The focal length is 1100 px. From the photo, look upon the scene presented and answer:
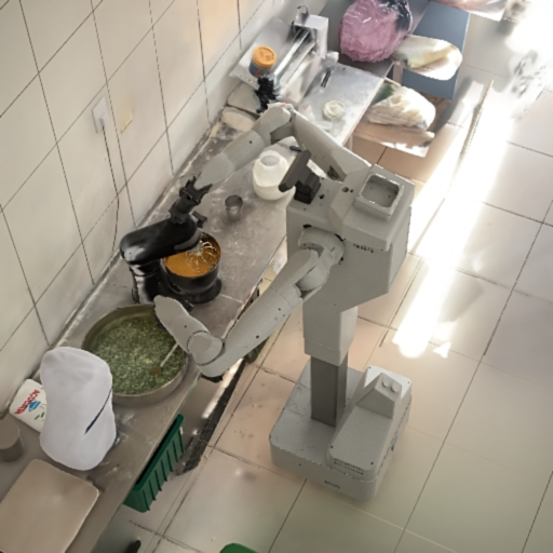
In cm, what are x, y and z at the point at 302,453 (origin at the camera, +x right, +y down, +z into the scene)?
(11.3, 75.5, 471.0)

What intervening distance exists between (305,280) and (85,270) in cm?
108.9

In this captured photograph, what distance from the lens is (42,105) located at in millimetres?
3571

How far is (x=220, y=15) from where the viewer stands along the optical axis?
4608 millimetres

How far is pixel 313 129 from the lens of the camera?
13.075ft

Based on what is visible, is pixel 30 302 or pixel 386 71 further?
pixel 386 71

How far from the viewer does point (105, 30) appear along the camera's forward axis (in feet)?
12.37

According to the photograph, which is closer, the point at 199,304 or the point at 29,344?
the point at 29,344

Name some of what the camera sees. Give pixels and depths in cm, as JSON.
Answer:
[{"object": "large white flour sack", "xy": [68, 423], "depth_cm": 377.1}]

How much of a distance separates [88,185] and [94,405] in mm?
845

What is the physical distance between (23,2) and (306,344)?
1723 mm

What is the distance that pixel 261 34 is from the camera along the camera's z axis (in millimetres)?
4958

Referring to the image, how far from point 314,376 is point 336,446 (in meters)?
0.32

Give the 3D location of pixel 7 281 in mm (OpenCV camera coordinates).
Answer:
(-922, 17, 3767)

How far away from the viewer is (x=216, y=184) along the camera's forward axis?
12.805 ft

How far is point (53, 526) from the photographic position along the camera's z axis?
379.1 cm

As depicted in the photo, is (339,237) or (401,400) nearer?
(339,237)

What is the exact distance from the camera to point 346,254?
3708mm
